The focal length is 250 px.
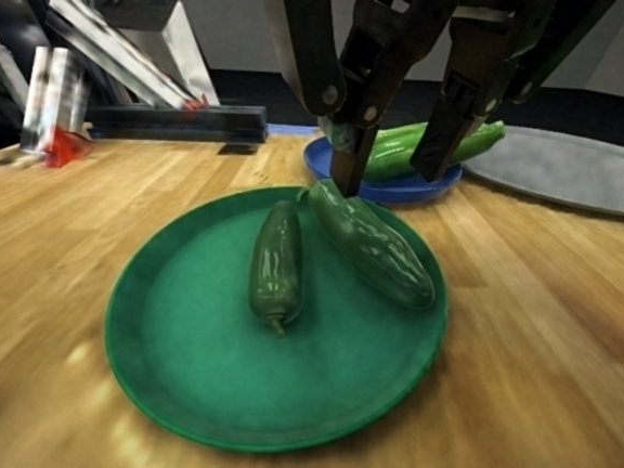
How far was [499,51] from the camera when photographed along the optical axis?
0.085m

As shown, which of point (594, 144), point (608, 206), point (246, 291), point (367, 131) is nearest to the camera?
point (367, 131)

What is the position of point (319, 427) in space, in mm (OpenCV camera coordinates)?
(3, 74, 94)

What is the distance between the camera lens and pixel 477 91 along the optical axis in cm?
10.2

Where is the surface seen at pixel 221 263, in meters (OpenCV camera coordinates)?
(-0.061, 0.020, 0.173)

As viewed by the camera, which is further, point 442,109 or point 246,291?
point 246,291

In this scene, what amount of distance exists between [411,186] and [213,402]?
0.253 m

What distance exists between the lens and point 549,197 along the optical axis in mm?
235

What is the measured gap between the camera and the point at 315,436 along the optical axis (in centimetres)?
8.5

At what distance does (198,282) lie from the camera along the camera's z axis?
160mm

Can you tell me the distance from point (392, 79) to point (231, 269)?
141 millimetres

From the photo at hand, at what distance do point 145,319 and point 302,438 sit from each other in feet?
0.339

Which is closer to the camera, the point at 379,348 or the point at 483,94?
the point at 483,94

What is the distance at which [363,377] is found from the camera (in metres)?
0.114

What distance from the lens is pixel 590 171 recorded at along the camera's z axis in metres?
0.314

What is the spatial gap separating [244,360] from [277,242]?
0.202ft

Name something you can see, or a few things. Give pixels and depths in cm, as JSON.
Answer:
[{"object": "dark green pepper", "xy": [340, 223], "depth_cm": 16.3}, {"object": "small pepper", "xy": [264, 276], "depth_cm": 12.3}, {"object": "grey round pizza pan", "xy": [601, 164], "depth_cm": 33.7}]

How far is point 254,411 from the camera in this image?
0.105 m
